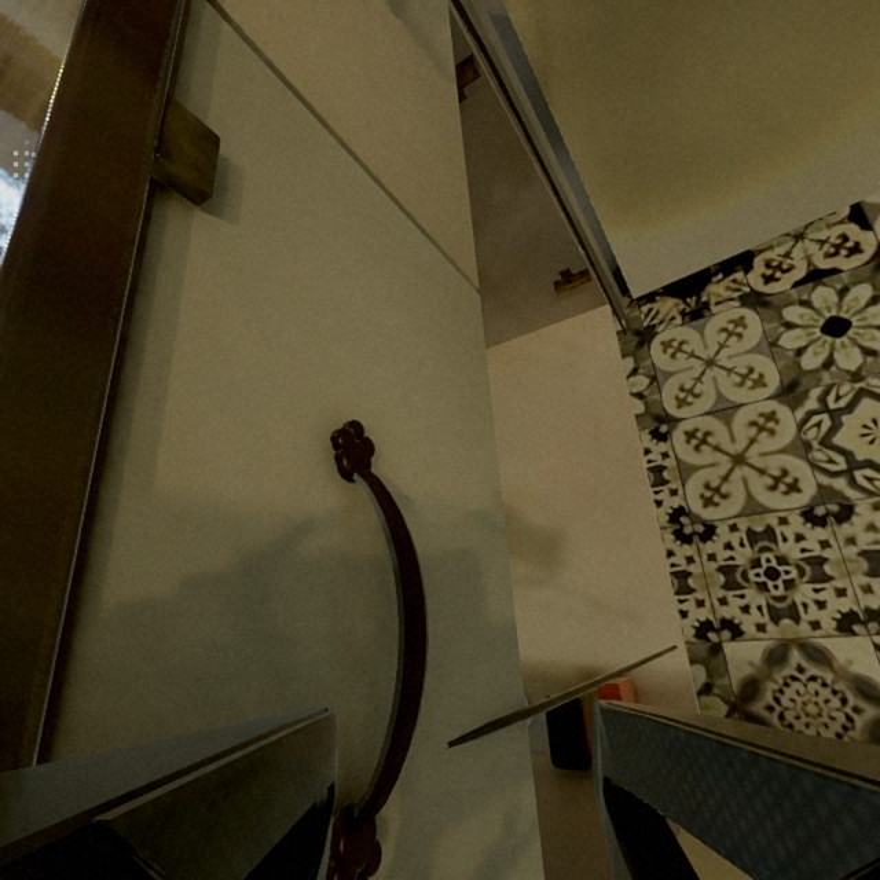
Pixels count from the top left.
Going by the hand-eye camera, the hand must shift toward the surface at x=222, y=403 up.
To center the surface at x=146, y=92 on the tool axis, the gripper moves 7.7 centimetres to the left and 13.8 centimetres up.
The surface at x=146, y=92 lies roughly 16.3 centimetres from the fingertips.
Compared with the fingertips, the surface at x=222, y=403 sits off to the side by 6.2 centimetres to the left.
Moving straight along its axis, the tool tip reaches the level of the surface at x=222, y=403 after 5.2 centimetres.
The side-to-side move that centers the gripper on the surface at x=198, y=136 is 7.1 centimetres to the left.
